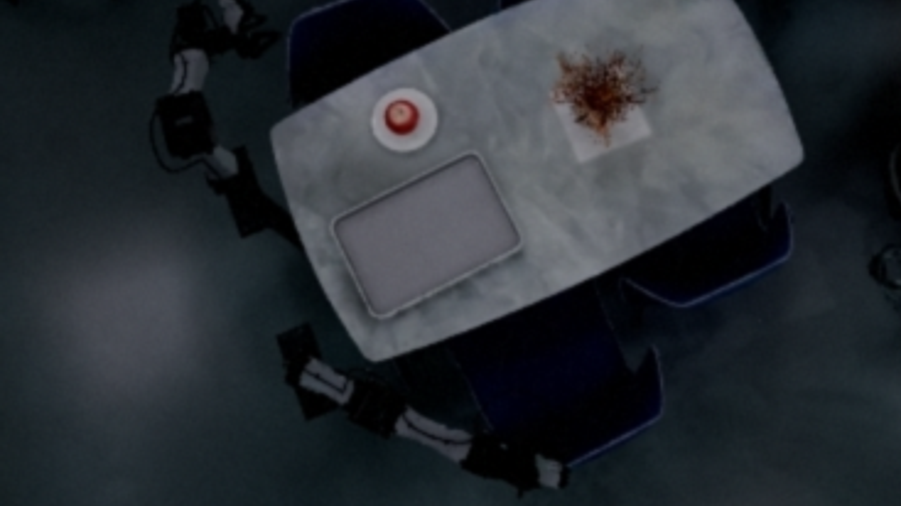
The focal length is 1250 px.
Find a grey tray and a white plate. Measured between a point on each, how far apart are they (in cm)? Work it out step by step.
Grey tray: pixel (401, 234), depth ≈ 295.5 cm
White plate: pixel (386, 133), depth ≈ 302.4 cm
Gap in the image plane ≈ 24.3 cm
Depth gap = 302.4 − 295.5 = 6.9 cm
Total distance = √(gap in the image plane² + depth gap²) = √(24.3² + 6.9²) = 25.3 cm
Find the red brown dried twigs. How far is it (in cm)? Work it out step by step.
Position in the image: (592, 97)
Edge pixels: (603, 65), (606, 130)
Size in the image = √((606 − 603)² + (130 − 65)²) = 65 px
Real size ≈ 15.1 cm
Depth = focal length × real size / size in the image = 1250 × 15.1 / 65 = 290.4 cm
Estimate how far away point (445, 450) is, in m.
2.581
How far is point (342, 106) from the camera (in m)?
3.045
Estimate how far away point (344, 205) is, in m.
2.985
